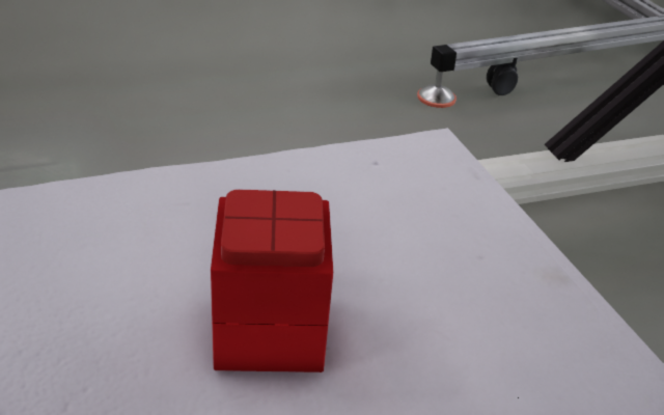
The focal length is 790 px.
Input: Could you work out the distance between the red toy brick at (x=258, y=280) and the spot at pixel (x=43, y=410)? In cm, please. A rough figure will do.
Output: I get 7 centimeters.
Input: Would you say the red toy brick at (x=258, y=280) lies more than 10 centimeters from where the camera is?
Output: yes
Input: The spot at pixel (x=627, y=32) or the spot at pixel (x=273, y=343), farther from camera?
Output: The spot at pixel (x=627, y=32) is further away.
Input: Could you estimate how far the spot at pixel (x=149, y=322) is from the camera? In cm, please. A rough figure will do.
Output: I'd estimate 23 centimeters.
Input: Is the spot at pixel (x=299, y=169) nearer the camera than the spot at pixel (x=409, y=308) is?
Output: no
